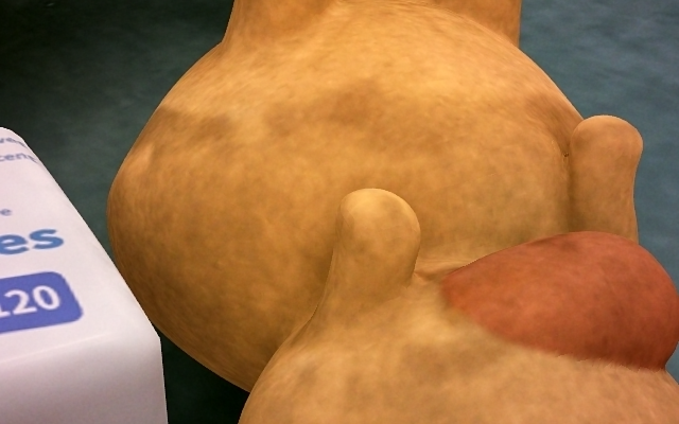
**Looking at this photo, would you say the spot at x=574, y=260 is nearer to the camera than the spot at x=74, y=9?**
Yes

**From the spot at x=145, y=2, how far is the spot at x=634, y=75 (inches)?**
About 9.4 inches

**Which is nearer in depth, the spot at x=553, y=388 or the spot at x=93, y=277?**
The spot at x=553, y=388

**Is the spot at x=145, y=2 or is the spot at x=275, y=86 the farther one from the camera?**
The spot at x=145, y=2

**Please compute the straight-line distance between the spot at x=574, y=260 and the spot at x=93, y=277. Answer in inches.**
About 4.8 inches

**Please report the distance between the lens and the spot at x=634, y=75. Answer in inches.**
About 21.8 inches

